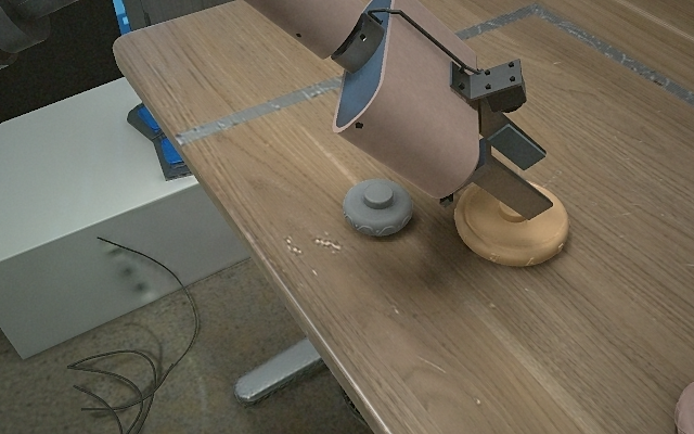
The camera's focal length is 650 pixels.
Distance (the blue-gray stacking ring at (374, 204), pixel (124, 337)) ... 44.9 in
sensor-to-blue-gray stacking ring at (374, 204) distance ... 21.1 in
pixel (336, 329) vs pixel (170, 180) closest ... pixel (336, 329)
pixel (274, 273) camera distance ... 20.3 in
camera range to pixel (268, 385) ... 54.2 in
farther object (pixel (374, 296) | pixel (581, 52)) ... pixel (581, 52)
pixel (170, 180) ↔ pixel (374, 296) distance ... 39.5 in
